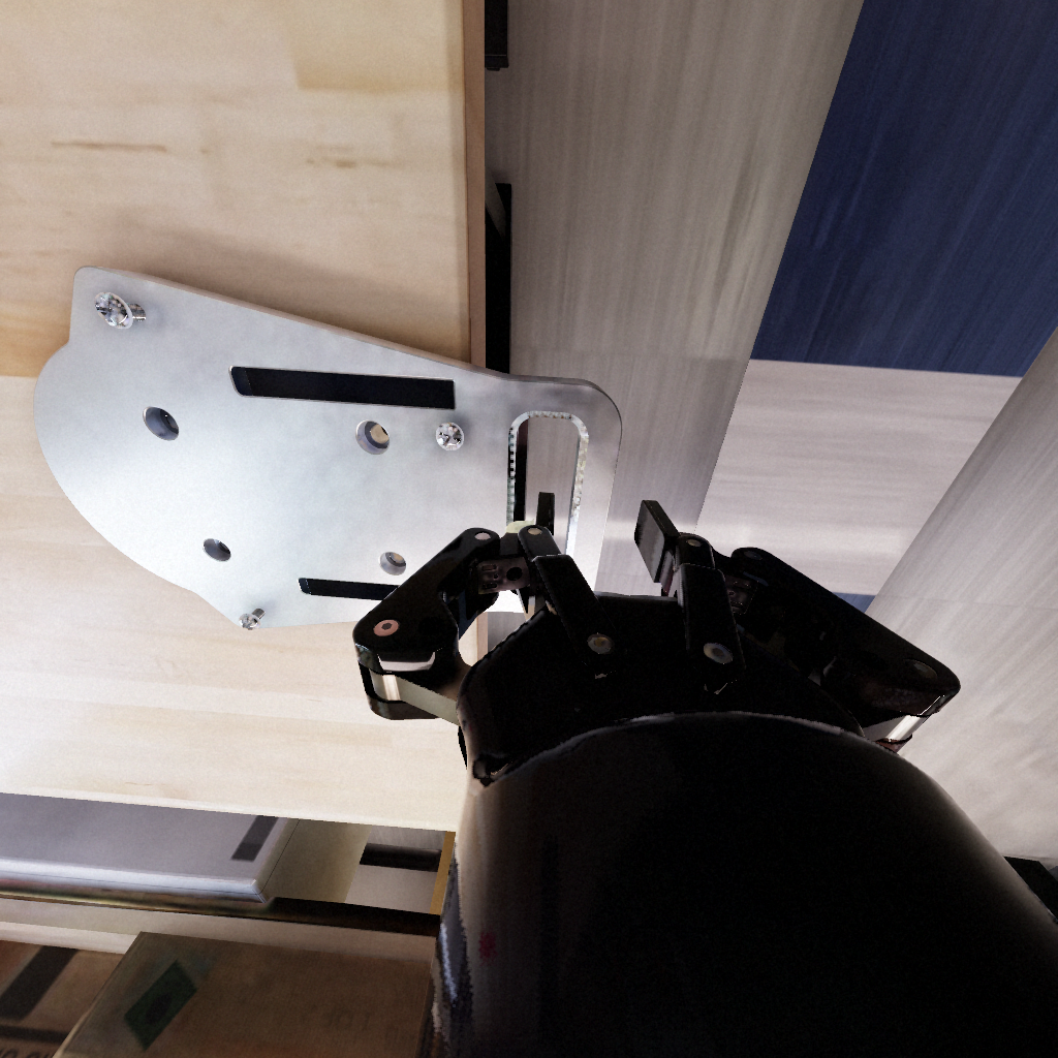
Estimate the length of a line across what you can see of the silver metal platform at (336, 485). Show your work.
Real span ≈ 27.7 cm
Edges: (33, 412), (601, 549)
Apparent span = √((601 − 33)² + (549 − 412)²) = 584 px
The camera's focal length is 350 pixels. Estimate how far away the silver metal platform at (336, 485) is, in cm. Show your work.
Depth = focal length × real span / apparent span = 350 × 27.7 / 584 = 16.6 cm
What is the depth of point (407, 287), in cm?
15.1
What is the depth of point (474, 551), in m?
0.112
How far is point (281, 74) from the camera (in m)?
0.123
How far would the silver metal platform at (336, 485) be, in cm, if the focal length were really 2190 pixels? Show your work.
Depth = focal length × real span / apparent span = 2190 × 27.7 / 584 = 103.9 cm
